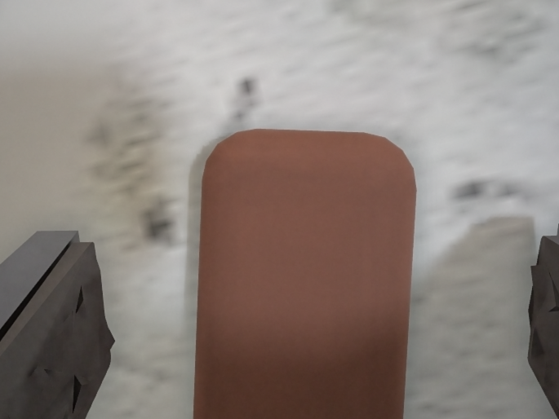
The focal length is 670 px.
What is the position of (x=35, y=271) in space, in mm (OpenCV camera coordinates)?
(-22, 6, 62)

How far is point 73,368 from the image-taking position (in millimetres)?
63

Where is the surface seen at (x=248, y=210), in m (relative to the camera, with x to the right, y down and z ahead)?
(-0.003, 0.000, 0.071)

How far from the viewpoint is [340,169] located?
6.9 cm

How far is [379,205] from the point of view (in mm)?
69

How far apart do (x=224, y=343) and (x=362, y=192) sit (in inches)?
0.86

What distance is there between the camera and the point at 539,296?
0.067m

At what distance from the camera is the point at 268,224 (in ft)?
0.231

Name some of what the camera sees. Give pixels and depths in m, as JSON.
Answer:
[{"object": "reddish-brown rounded bar", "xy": [336, 299], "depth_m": 0.070}]

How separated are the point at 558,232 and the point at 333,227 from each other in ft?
0.074

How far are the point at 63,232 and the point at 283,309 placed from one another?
0.96 inches

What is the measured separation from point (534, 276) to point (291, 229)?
2.5 cm

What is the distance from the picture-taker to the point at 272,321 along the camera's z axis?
0.232 ft

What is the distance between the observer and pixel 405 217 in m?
0.070

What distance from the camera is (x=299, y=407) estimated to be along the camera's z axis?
0.071 metres
